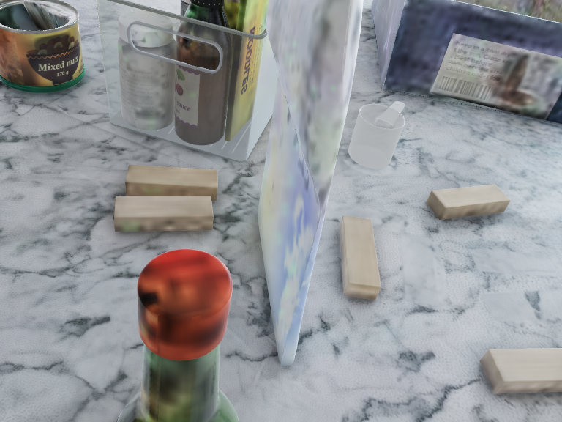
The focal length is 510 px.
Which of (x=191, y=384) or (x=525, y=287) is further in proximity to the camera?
(x=525, y=287)

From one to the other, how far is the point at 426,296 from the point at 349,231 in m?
0.078

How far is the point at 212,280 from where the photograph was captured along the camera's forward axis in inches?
5.27

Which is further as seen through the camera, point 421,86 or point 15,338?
point 421,86

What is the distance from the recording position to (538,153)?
583 mm

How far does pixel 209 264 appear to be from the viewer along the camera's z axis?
138 millimetres

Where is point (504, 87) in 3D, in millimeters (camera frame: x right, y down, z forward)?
(275, -152, 622)

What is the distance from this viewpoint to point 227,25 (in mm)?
426

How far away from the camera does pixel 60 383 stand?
29.5 centimetres

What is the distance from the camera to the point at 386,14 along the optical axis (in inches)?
28.14

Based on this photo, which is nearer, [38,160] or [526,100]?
[38,160]

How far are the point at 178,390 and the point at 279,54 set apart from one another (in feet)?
0.593

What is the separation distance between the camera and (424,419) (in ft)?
1.029

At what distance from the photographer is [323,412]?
307 millimetres

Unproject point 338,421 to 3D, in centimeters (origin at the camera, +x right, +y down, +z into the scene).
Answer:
(3.5, 12.7, 30.4)

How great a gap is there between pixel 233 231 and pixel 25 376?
17.9 cm

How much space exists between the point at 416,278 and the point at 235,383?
6.76 inches
